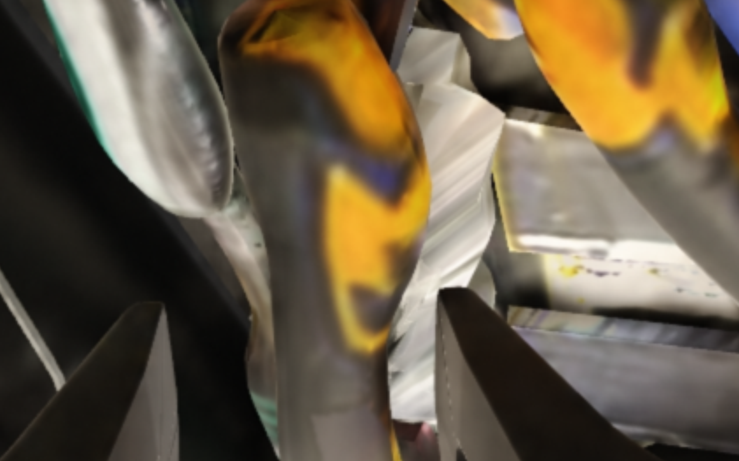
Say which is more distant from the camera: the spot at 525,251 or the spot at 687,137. spot at 525,251
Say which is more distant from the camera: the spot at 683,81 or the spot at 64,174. spot at 64,174
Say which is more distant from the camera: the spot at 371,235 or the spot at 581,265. spot at 581,265
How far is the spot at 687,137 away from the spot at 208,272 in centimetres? 7.3
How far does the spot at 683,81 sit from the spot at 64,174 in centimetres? 7.2
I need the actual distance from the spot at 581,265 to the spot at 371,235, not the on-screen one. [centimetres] 4.7
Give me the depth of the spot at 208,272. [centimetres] 16.2
